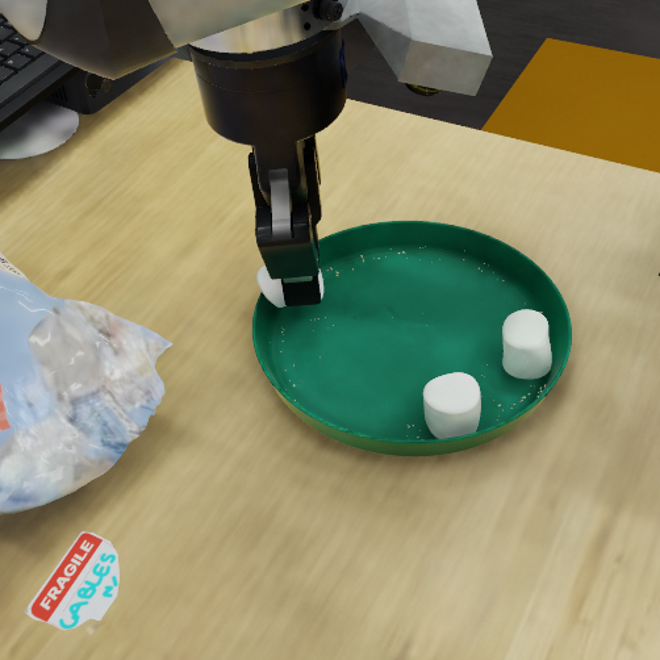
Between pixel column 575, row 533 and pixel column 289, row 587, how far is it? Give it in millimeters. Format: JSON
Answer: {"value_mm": 144}
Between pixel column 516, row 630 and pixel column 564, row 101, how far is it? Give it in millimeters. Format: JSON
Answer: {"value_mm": 1852}
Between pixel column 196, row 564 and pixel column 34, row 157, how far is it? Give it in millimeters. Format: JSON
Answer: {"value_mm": 398}
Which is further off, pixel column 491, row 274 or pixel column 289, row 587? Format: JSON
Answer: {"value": "pixel column 491, row 274"}
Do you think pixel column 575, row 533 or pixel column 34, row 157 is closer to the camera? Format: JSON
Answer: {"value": "pixel column 575, row 533"}
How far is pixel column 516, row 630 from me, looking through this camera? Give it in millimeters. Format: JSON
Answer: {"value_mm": 456}
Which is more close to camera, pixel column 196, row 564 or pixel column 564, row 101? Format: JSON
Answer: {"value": "pixel column 196, row 564"}
